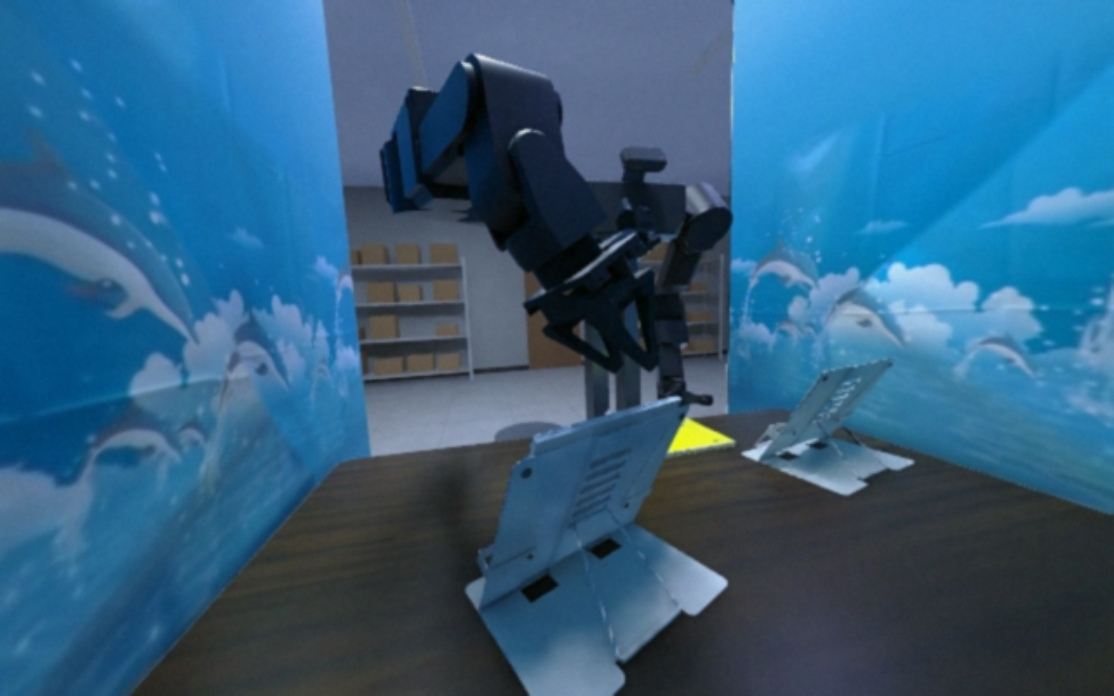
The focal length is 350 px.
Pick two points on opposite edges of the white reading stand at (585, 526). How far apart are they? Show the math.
Actual size ≈ 17.7 cm
Edges: (559, 447), (630, 657)
Size in the image = √((630 - 559)² + (657 - 447)²) = 222 px
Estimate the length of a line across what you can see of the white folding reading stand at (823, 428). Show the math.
Actual size ≈ 15.5 cm
Edges: (814, 384), (836, 492)
Size in the image = √((836 - 814)² + (492 - 384)²) = 110 px
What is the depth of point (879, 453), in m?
0.607
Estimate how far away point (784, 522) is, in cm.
43.5
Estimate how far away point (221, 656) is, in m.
0.292
